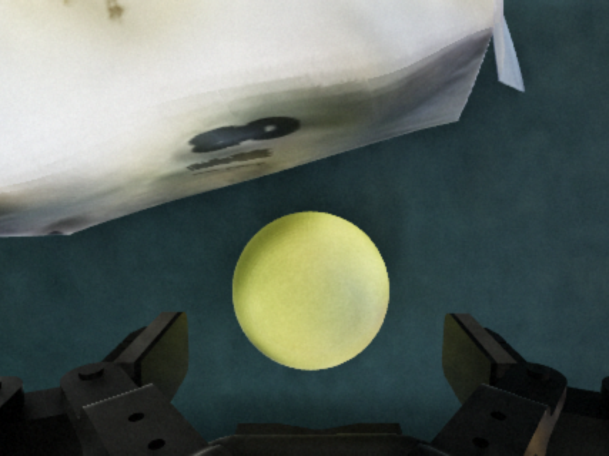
straight-line distance the yellow ball at column 310, row 278 to the surface at column 274, row 307 = 1.7 cm
shallower of the surface at column 6, row 86 and the yellow ball at column 310, row 278 = the surface at column 6, row 86
range the surface at column 6, row 86 to the surface at column 3, row 12 = 1.7 cm
depth to the surface at column 3, row 12 = 10.6 cm
farthest of the surface at column 49, row 116 and the surface at column 265, row 338 = the surface at column 265, row 338
